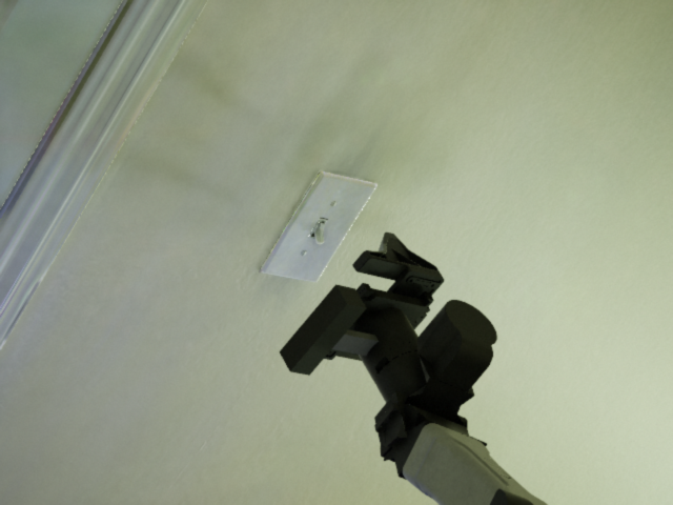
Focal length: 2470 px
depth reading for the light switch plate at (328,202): 243 cm.
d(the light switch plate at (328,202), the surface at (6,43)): 45 cm.
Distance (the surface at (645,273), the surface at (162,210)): 71 cm.
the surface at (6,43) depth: 209 cm.
